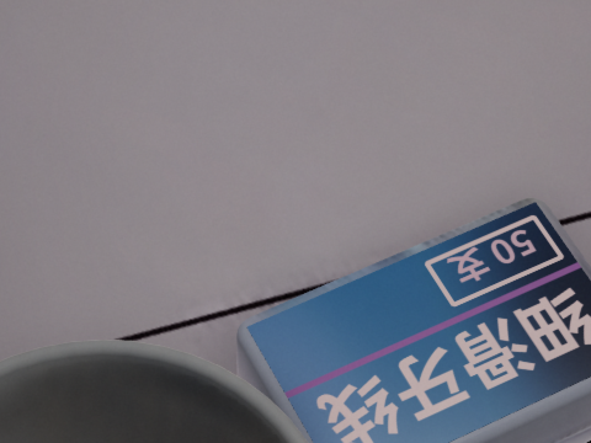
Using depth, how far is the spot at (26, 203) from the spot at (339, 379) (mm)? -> 108 mm
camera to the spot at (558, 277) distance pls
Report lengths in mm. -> 448 mm
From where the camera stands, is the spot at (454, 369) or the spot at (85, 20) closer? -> the spot at (454, 369)
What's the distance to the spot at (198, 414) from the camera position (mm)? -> 414 mm
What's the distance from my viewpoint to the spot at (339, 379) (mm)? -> 432 mm
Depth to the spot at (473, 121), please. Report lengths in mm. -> 511 mm
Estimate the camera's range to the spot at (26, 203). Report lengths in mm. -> 494 mm
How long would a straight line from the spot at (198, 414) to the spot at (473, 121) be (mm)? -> 137 mm
